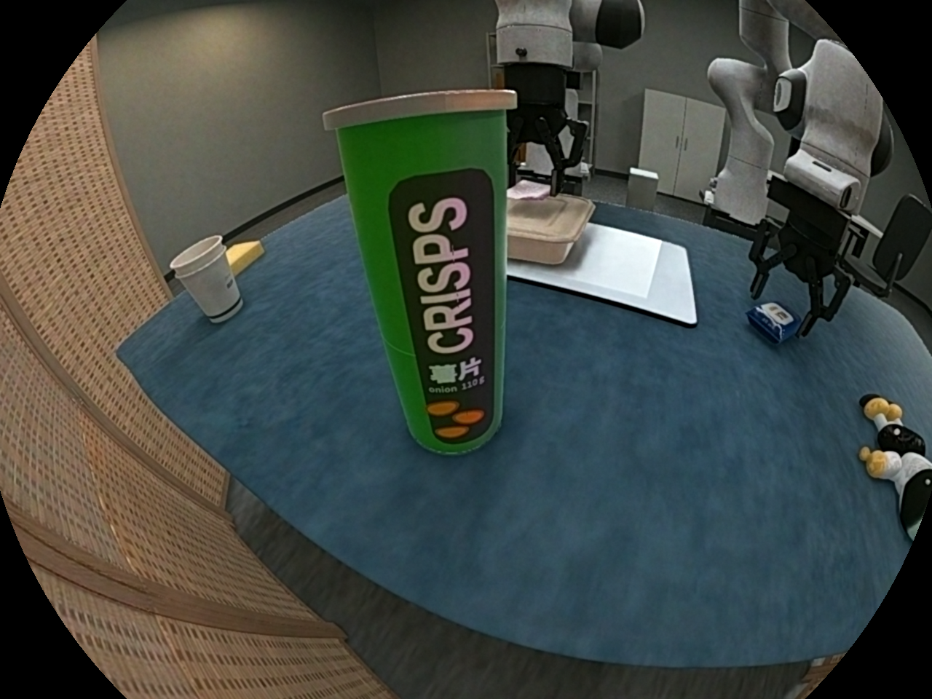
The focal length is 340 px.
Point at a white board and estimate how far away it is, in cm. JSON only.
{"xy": [620, 282], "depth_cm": 36.0}
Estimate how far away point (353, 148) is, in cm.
10.0
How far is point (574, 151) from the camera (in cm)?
33.4
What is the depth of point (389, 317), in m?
0.150
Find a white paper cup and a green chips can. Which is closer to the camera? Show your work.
White paper cup: at (198, 258), depth ≈ 29.7 cm
Green chips can: at (432, 287), depth ≈ 13.2 cm
Comparison: 13.2 < 29.7
Closer to the camera: green chips can
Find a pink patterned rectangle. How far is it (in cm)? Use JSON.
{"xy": [536, 193], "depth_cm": 39.8}
